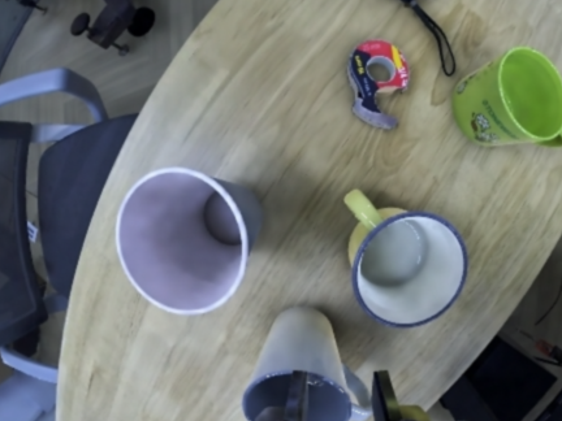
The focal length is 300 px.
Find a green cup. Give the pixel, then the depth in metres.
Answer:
(531, 89), 0.208 metres

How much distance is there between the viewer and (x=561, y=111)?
17.2 centimetres

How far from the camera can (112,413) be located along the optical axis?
376mm

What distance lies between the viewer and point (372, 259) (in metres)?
0.288

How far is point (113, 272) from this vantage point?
0.335 m

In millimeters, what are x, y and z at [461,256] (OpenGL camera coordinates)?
(142, -36, -205)

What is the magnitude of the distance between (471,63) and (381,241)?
228mm

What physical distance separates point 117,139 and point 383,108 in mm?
516

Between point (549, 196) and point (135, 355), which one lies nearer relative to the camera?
point (549, 196)

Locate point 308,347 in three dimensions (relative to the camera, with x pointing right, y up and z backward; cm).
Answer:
(2.0, -10.8, -21.9)

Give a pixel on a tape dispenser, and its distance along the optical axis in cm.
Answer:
(377,47), 25.4 cm

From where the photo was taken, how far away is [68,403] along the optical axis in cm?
39.2

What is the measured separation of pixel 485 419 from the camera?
1.322 feet

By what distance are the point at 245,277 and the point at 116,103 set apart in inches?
41.42

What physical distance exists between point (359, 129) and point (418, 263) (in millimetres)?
150

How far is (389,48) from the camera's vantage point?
0.252 metres

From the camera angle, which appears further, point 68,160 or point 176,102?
point 68,160

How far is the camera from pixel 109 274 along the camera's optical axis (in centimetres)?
33.6

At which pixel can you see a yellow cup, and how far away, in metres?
(426, 257), 0.275 metres

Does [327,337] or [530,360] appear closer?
[327,337]
